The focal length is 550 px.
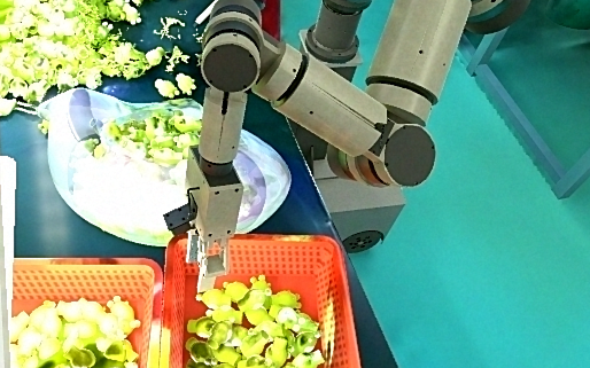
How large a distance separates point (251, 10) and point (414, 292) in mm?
1444

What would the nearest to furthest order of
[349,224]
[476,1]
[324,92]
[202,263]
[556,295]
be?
[324,92], [202,263], [476,1], [349,224], [556,295]

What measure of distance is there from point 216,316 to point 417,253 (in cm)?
120.3

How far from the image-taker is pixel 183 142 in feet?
3.164

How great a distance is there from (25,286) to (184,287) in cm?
24.4

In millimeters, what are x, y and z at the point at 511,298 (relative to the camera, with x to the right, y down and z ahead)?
(724, 386, 1899)

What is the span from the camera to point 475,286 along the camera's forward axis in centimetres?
190.3

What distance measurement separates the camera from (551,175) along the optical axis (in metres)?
2.227

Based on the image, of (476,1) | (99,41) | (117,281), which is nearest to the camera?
(476,1)

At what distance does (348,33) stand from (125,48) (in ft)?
1.721

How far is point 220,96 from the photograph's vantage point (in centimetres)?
54.8

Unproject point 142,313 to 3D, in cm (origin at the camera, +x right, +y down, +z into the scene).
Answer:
(-24.5, 20.8, 86.8)

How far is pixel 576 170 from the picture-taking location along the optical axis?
6.906ft

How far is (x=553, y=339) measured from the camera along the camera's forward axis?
1.834 meters

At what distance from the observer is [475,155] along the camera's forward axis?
2278 mm

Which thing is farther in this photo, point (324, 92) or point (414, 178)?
point (414, 178)

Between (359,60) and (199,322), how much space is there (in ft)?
2.698

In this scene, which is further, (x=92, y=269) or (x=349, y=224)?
(x=349, y=224)

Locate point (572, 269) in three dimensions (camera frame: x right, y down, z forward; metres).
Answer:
(0.980, 0.306, 2.017)

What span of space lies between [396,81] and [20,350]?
2.135 feet

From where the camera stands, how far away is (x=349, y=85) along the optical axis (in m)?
0.604

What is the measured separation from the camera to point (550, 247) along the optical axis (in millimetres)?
2062

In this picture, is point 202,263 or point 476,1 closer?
point 202,263
